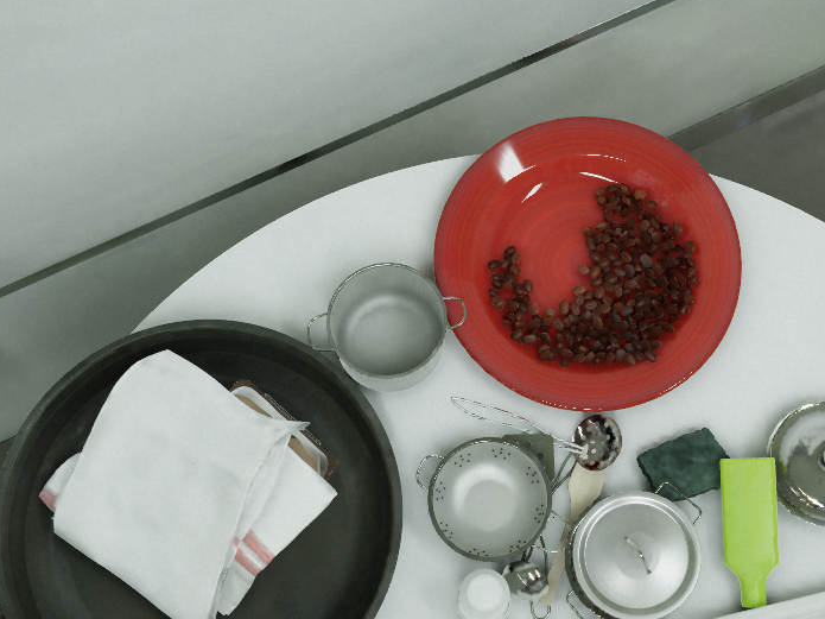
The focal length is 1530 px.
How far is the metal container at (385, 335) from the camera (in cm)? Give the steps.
Actual span ≈ 10.1 cm
Opposite edges: (350, 376), (422, 273)
Span in the image = √((422 − 350)² + (376 − 273)²) = 126 px
Distance from the camera = focal length × actual span ÷ span in the image = 1530 × 10.1 ÷ 126 = 122.6 cm
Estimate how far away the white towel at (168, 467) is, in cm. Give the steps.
Actual span ≈ 17.4 cm
Opposite edges: (97, 416), (281, 550)
Span in the image = √((281 − 97)² + (550 − 416)²) = 228 px
Distance from the camera = focal length × actual span ÷ span in the image = 1530 × 17.4 ÷ 228 = 116.8 cm
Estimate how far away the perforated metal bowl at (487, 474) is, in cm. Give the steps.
Actual span ≈ 9.7 cm
Opposite edges: (469, 440), (513, 557)
Span in the image = √((513 − 469)² + (557 − 440)²) = 125 px
Distance from the camera = focal length × actual span ÷ span in the image = 1530 × 9.7 ÷ 125 = 118.7 cm
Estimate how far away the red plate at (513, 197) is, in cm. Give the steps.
Actual span ≈ 25.8 cm
Opposite edges: (537, 123), (640, 404)
Span in the image = √((640 − 537)² + (404 − 123)²) = 299 px
Distance from the camera = focal length × actual span ÷ span in the image = 1530 × 25.8 ÷ 299 = 132.0 cm
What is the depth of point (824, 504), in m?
1.213
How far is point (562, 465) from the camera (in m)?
1.242
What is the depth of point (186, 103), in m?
1.294
